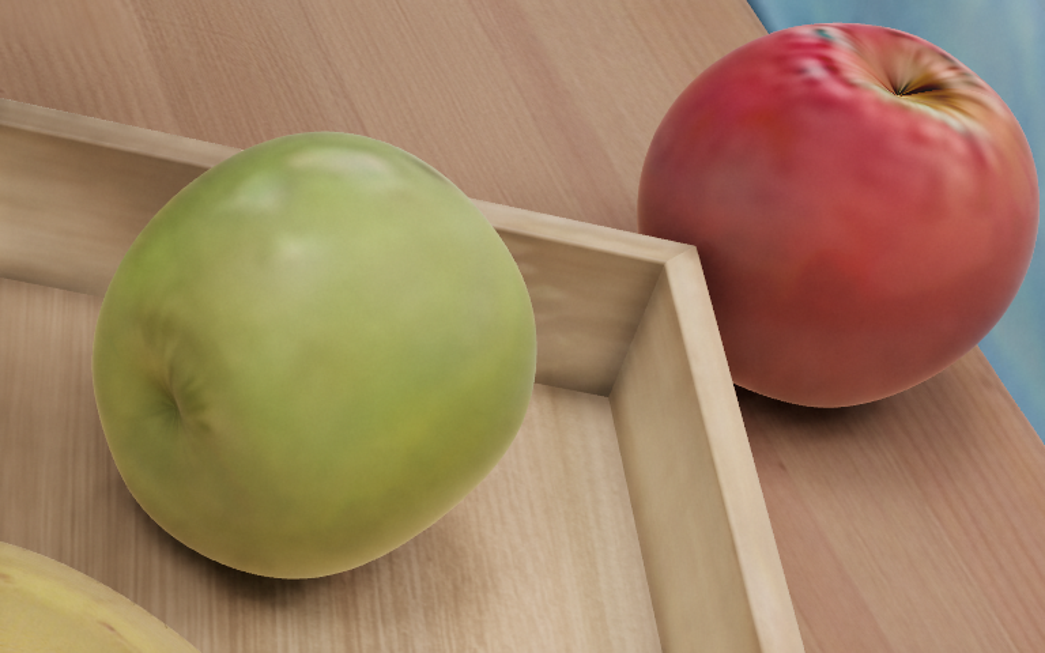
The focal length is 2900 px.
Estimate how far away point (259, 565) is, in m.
0.472
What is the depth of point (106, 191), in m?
0.531
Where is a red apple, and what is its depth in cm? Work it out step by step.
Pixel: (799, 192)
Opposite edges: (744, 44), (948, 367)
Size in the image = sqrt((948 - 744)^2 + (367 - 44)^2) = 382 px
Real size ≈ 7.6 cm
Distance from the camera = focal length * real size / size in the image = 2900 * 7.6 / 382 = 57.7 cm
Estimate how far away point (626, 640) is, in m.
0.512
